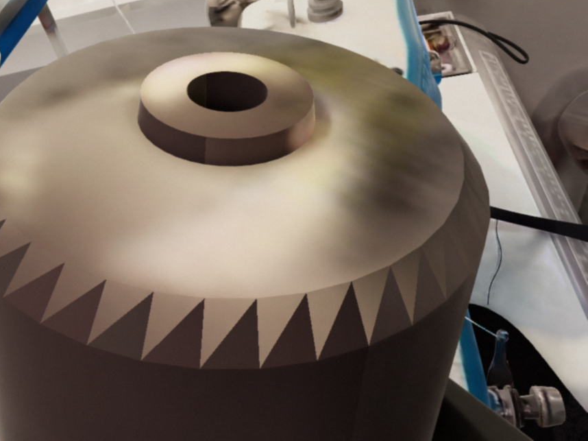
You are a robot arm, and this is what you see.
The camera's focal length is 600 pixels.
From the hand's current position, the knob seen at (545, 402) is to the right.
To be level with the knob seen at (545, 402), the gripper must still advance 8.3cm.
